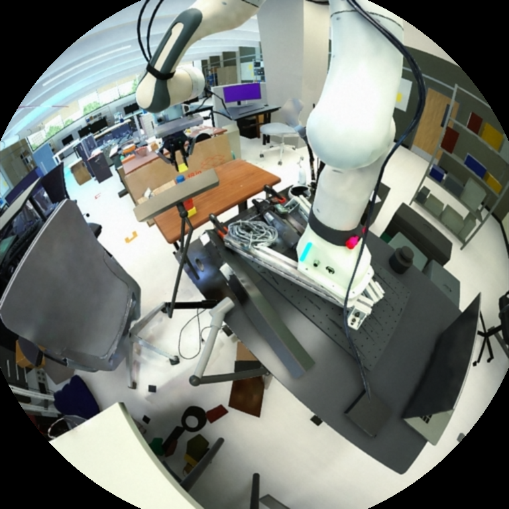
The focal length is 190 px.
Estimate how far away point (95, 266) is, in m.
0.539
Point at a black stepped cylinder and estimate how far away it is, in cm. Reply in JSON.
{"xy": [399, 256], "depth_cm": 50.4}
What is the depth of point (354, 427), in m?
0.273
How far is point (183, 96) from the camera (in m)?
0.313
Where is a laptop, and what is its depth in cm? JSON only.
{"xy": [454, 337], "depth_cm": 26.7}
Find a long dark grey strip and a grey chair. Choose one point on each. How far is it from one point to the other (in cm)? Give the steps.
Long dark grey strip: pixel (277, 331), depth ~ 42.1 cm
Grey chair: pixel (80, 292), depth ~ 44.0 cm
Offset across the image ~ 63.0 cm
Depth offset = 44.0 - 42.1 = 1.9 cm
Distance = sqrt(offset across the image**2 + depth offset**2) = sqrt(63.0**2 + 1.9**2) = 63.0 cm
